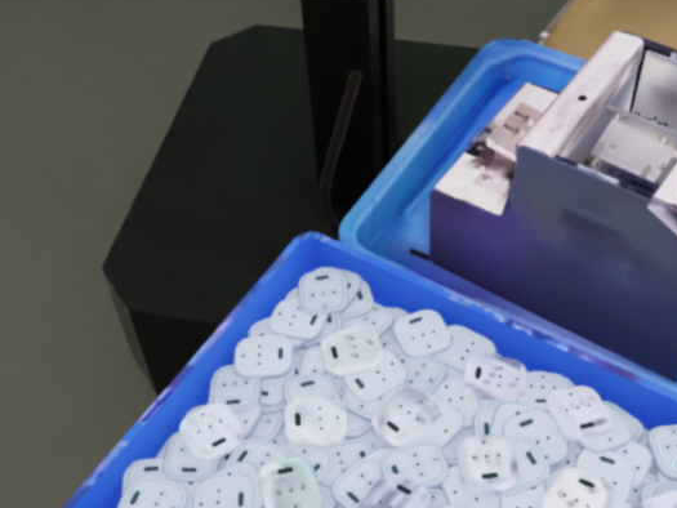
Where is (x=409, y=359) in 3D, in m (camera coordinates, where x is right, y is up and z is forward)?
(0.043, -0.064, 0.640)

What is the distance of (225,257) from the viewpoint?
142.6 cm

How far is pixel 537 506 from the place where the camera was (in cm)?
56.3

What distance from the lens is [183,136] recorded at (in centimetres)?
158.6

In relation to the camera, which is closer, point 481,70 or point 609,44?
point 609,44

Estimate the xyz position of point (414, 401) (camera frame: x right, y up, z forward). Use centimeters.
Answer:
(4.4, -8.6, 61.6)

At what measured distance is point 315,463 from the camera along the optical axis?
1.957ft

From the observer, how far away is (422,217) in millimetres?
746

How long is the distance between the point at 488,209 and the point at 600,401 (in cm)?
13.4

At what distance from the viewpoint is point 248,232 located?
145.2cm

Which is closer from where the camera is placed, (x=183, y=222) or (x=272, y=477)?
(x=272, y=477)

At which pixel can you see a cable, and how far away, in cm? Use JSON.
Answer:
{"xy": [326, 210], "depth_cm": 75.4}

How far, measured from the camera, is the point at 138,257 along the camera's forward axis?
1.43m

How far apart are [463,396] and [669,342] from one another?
0.13m

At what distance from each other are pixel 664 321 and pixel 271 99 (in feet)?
3.58

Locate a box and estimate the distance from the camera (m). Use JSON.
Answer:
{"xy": [561, 249], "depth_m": 0.626}

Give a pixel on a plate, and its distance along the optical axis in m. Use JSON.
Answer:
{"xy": [161, 497], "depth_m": 0.588}

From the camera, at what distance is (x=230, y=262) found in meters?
1.42

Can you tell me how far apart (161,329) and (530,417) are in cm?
86.5

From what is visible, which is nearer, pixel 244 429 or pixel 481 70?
pixel 244 429
